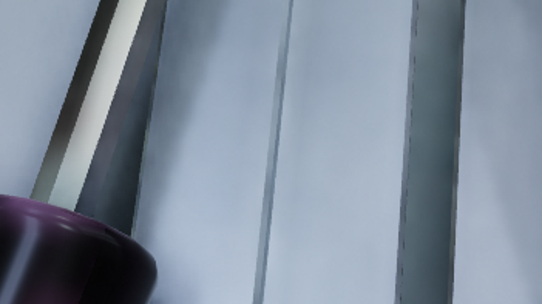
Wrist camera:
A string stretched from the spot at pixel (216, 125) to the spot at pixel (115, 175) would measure one centimetre.
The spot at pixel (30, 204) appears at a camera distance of eleven centimetres.
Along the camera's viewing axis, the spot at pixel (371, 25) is thirteen centimetres out.
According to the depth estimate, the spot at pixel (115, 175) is thirteen centimetres from the camera.
